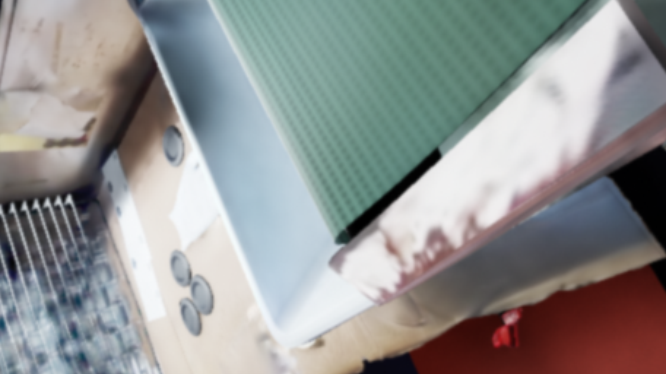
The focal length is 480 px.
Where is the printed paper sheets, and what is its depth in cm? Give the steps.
Location: (120, 186)
Edges: (109, 156), (158, 318)
Span in the image = √((158 - 109)² + (318 - 156)²) = 169 px
Physical span ≈ 33.3 cm
Depth = focal length · physical span / span in the image = 480 · 33.3 / 169 = 94.6 cm
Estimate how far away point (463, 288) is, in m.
0.450
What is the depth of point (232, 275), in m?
0.723
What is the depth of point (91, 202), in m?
1.043
